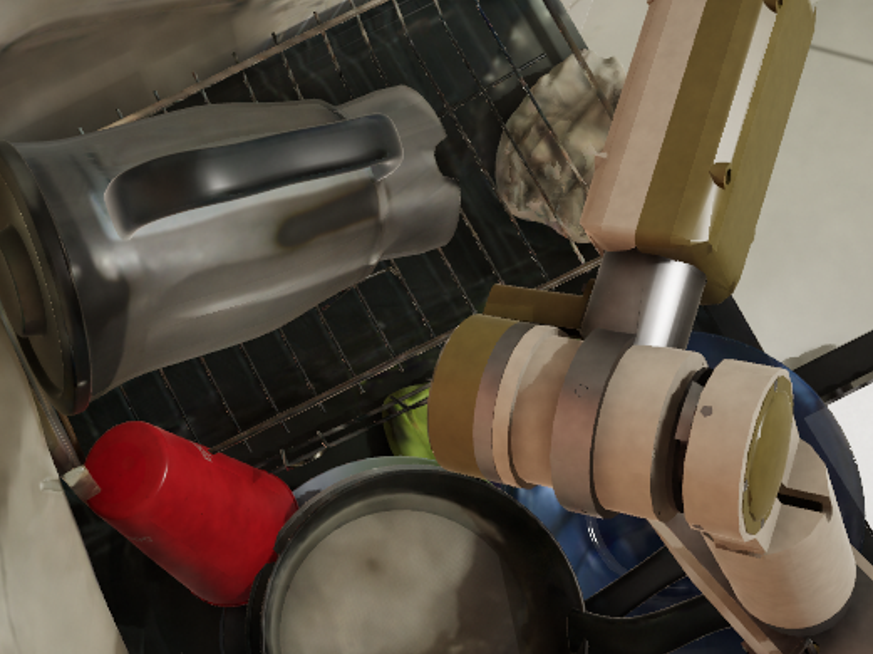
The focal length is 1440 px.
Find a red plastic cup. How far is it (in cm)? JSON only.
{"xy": [222, 544], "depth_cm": 89.2}
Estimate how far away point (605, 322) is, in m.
0.432
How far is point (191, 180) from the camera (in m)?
0.752
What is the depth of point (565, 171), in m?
1.008
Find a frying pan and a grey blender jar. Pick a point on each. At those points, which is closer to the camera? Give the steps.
Frying pan: pixel (468, 617), depth ≈ 91.7 cm
Grey blender jar: pixel (267, 207), depth ≈ 82.1 cm
Comparison: 82.1 < 91.7
Closer to the camera: grey blender jar
